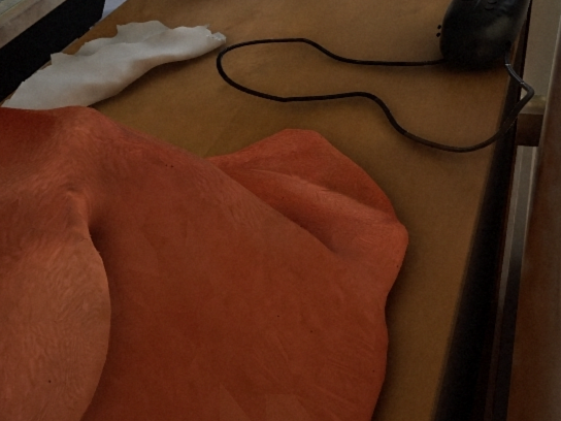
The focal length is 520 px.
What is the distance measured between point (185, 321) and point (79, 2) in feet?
2.863

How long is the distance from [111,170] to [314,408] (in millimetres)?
127

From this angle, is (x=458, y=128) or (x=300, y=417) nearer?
(x=300, y=417)

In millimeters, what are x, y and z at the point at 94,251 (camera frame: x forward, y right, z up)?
(179, -62, -13)

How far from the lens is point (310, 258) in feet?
0.836

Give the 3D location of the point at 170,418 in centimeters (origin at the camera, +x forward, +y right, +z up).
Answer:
(20.0, -4.1, -7.7)

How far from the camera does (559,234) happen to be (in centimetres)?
36.4

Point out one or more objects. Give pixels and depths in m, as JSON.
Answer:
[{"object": "small white cloth", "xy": [108, 61], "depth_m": 0.507}, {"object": "black alarm clock", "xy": [477, 7], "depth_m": 0.399}]

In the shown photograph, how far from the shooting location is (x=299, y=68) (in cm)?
46.8

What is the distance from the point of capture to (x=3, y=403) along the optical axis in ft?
0.528

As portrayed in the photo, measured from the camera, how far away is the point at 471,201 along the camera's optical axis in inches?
12.55

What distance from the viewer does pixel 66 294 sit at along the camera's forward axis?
171mm

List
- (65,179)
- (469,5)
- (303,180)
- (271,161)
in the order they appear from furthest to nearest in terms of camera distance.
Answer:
(469,5) → (271,161) → (303,180) → (65,179)

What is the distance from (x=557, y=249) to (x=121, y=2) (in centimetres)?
208.2

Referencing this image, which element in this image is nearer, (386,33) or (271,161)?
(271,161)

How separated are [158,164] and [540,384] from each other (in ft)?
1.023

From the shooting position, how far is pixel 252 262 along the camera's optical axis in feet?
0.749

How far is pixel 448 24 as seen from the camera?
406mm
